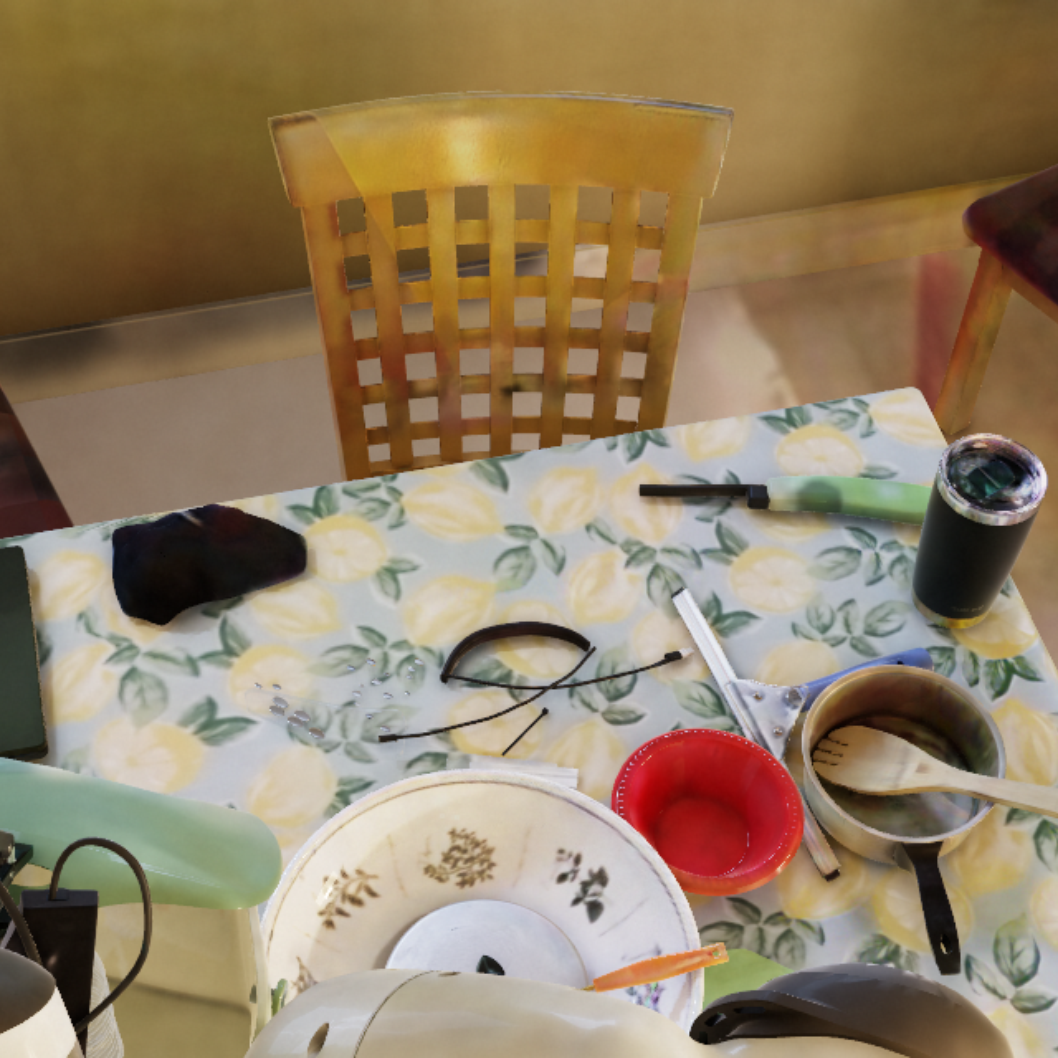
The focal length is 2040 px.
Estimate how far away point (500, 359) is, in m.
2.09
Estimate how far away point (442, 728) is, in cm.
170.7
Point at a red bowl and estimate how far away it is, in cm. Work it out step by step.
Pixel: (736, 800)
Endpoints: (653, 738), (775, 875)
Apparent size = sqrt((775 - 653)^2 + (875 - 738)^2) = 183 px
Real size: about 14.9 cm
Distance from the camera = focal length * real size / apparent size = 2040 * 14.9 / 183 = 166.1 cm
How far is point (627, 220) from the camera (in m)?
1.96
